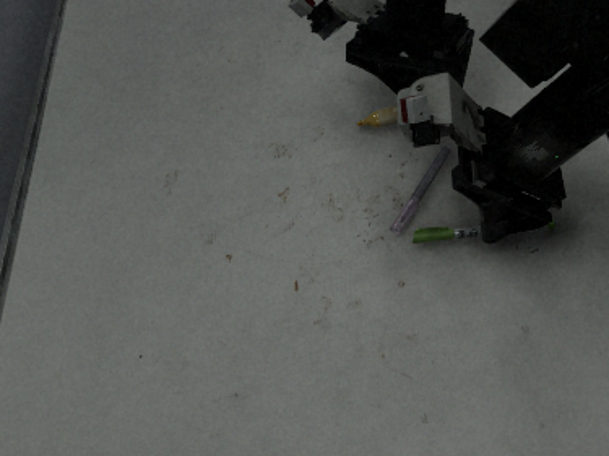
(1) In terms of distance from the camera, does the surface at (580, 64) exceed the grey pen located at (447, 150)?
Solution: nope
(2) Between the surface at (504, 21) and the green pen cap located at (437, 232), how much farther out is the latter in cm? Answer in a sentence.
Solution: The green pen cap located at (437, 232) is more remote from the camera than the surface at (504, 21) by 20.3 cm.
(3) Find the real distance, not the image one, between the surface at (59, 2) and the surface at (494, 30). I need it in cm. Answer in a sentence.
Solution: distance from the surface at (59, 2) to the surface at (494, 30) is roughly 96.9 cm
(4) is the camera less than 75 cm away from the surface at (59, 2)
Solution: nope
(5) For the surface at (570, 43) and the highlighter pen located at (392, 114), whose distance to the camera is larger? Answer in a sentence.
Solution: Measured from the camera, the farther of the surface at (570, 43) and the highlighter pen located at (392, 114) is the highlighter pen located at (392, 114).
